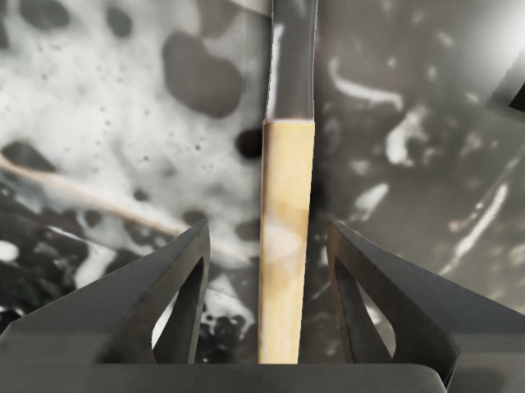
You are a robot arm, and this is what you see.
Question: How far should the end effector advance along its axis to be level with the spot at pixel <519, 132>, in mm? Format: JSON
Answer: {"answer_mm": 12}

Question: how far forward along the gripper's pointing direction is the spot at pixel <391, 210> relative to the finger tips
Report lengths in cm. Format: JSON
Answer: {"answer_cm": 1.0}

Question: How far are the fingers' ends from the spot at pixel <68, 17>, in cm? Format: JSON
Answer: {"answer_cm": 10.0}

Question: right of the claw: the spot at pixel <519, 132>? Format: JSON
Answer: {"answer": true}

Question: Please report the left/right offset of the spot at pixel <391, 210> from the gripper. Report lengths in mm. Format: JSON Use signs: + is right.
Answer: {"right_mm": 51}

